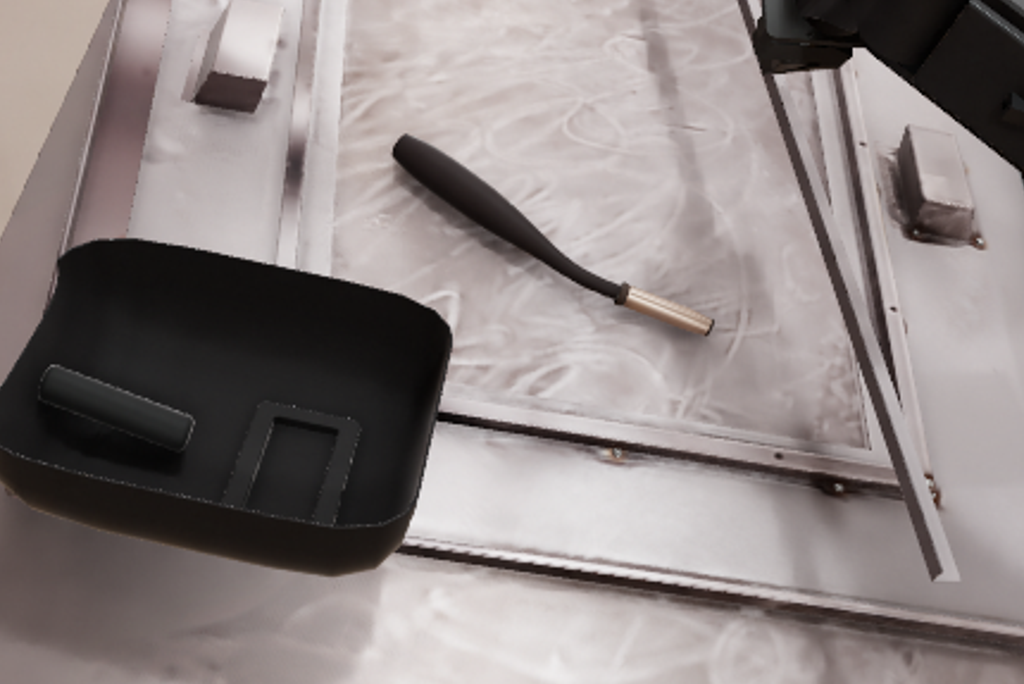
> Would you mind estimating how wide the black curved shell is?
273 mm
> Does the long silver metal strip at 894,432 or the black welding torch sit farther from the camera?
the black welding torch
> Tell me how far into the scene the black curved shell sits, measured from the camera.
768 mm
